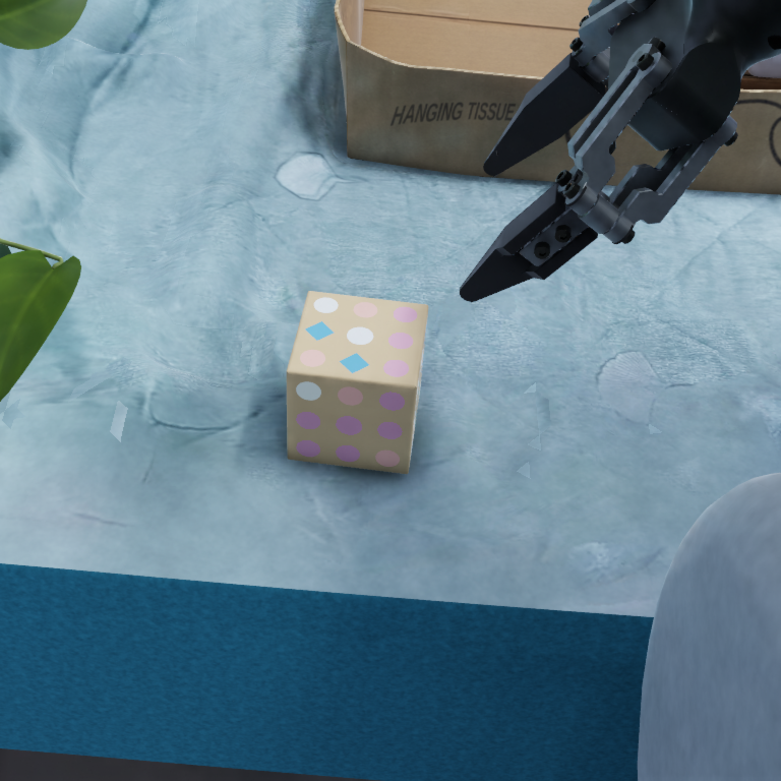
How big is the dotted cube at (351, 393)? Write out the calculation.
Physical size ≈ 7.8 cm
Endpoints: (343, 466), (363, 297)
Size in pixels = √((363 - 343)² + (466 - 297)²) = 170 px
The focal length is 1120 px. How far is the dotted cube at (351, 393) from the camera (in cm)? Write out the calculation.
Distance from the camera = focal length · physical size / size in pixels = 1120 · 7.8 / 170 = 51.4 cm
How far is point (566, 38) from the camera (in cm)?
81.1
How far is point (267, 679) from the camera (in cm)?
51.4
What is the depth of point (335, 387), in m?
0.481
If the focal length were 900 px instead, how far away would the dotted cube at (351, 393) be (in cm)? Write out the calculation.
Distance from the camera = focal length · physical size / size in pixels = 900 · 7.8 / 170 = 41.3 cm
